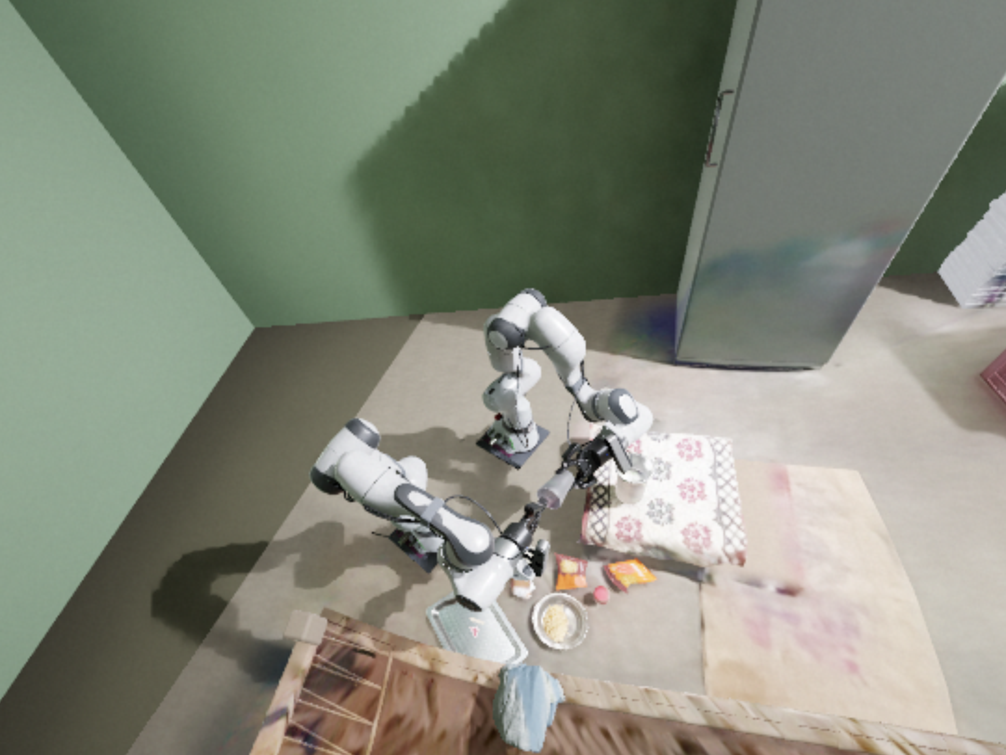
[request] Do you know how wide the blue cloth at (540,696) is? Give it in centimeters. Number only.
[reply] 13.9
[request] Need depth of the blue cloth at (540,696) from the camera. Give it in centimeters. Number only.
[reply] 94.1
